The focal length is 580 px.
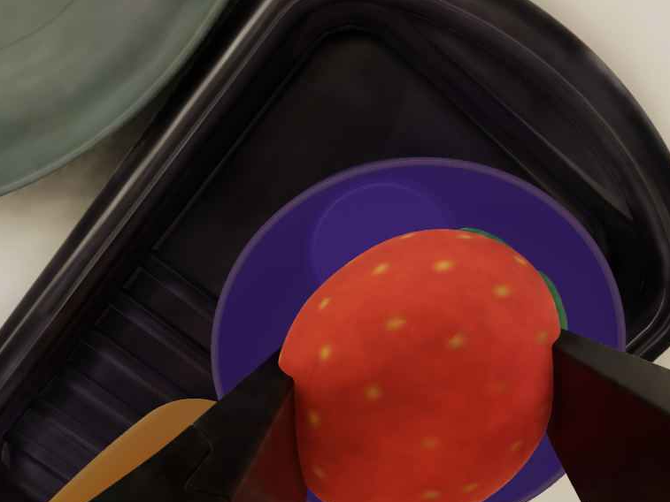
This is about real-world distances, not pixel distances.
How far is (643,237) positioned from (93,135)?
152 millimetres

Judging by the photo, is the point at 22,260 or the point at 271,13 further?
the point at 22,260

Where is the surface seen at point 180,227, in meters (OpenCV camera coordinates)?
(-0.050, -0.008, 0.187)

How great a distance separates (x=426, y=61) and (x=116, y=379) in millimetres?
148

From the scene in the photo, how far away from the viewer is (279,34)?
14.8 cm

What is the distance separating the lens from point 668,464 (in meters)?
0.068

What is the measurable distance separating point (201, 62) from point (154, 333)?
0.094 m

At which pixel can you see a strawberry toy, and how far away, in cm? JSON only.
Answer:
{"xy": [435, 422], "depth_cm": 8.2}

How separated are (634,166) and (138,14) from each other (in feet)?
0.468

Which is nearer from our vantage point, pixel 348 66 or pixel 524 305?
pixel 524 305

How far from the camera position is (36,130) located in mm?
168

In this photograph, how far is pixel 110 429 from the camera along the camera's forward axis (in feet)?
0.680

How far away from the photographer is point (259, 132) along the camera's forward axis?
0.179 metres

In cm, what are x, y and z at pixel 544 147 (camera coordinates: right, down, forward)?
(5.8, -2.9, 16.2)

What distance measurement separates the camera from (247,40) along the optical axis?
0.478 feet

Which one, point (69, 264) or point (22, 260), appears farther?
point (22, 260)

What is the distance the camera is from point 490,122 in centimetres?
17.7

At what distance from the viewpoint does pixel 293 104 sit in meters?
0.177
